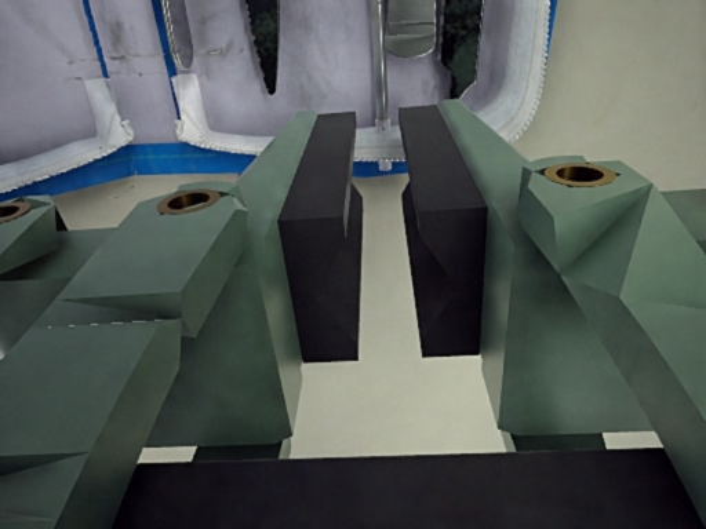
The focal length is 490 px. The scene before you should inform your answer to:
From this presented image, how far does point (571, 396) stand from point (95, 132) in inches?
4.40

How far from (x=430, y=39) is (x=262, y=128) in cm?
4.2

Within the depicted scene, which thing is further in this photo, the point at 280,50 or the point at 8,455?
the point at 280,50

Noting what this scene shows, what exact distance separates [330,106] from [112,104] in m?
0.049

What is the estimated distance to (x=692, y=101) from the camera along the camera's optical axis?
4.36 inches

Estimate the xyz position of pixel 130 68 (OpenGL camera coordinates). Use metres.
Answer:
(-0.049, 0.043, -0.109)

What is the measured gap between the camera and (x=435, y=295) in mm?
66

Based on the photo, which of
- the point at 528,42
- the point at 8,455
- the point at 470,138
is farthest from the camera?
the point at 528,42

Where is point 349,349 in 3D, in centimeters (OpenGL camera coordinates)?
(0.0, -1.1, -6.5)

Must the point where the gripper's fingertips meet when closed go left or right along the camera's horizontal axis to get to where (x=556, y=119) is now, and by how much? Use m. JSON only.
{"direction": "right", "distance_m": 0.042}

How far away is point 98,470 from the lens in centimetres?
2.2

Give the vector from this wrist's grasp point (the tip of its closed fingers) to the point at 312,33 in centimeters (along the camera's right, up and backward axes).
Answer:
(-1.4, 2.8, -0.4)

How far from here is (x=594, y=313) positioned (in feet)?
0.104

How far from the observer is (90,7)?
4.10 inches

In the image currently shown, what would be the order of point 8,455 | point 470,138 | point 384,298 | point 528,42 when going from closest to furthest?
1. point 8,455
2. point 470,138
3. point 528,42
4. point 384,298

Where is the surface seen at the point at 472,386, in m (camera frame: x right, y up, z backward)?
(0.038, -0.039, -0.157)

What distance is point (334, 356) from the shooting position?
0.065 meters

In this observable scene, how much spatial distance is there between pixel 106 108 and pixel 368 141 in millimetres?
59

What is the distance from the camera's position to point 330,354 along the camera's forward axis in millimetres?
65

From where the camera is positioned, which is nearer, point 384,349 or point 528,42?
point 528,42

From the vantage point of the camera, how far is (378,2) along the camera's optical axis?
9.8 cm

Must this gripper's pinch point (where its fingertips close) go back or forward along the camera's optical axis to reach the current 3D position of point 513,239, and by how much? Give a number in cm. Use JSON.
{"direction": "back", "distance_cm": 5.6}

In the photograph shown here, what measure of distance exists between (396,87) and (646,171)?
0.064 meters

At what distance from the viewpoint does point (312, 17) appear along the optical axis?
103mm

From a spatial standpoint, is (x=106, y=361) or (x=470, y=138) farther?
(x=470, y=138)

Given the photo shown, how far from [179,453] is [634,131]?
0.576 feet

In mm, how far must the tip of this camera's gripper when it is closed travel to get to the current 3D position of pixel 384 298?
51
